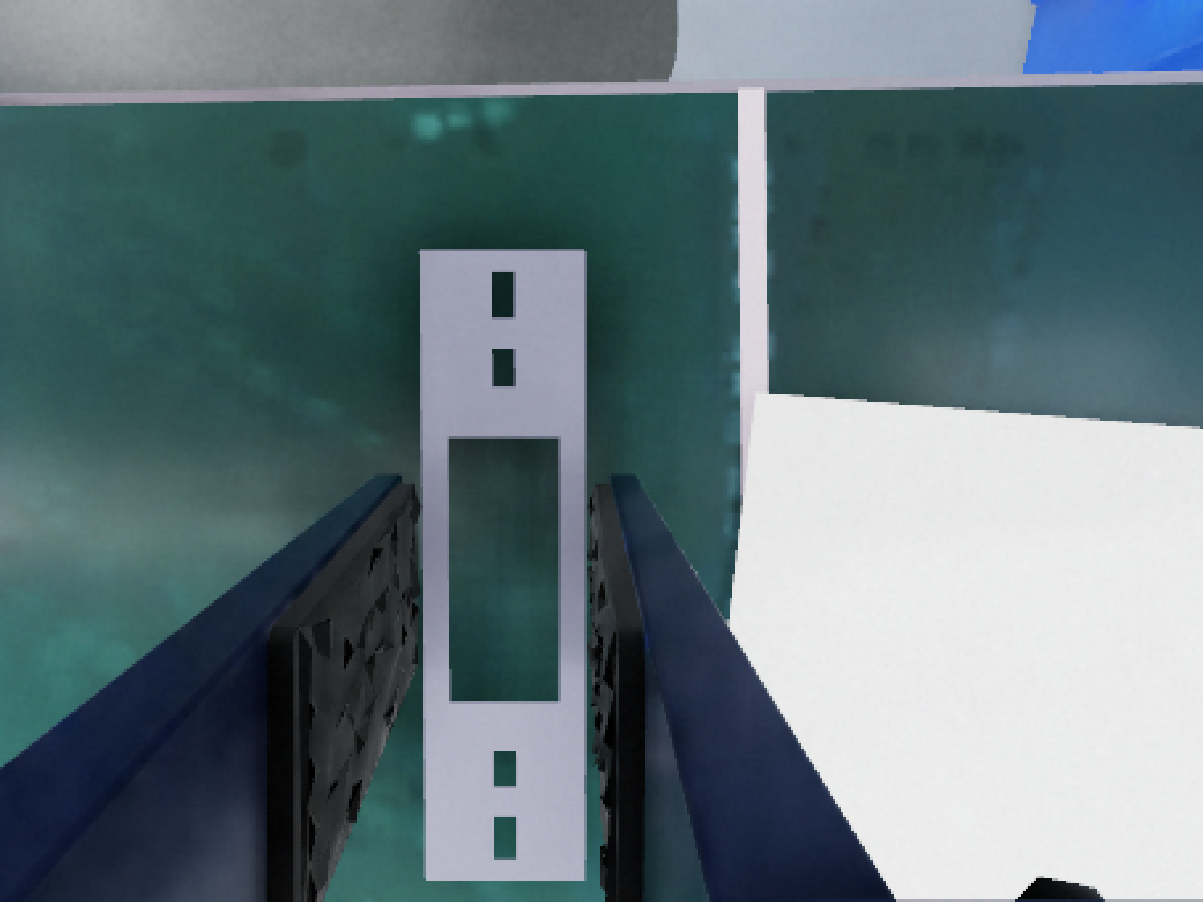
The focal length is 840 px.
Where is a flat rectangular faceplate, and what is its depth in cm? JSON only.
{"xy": [469, 768], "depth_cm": 11.2}
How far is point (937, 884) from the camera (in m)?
0.132
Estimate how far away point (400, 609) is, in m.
0.101
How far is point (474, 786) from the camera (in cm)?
11.3
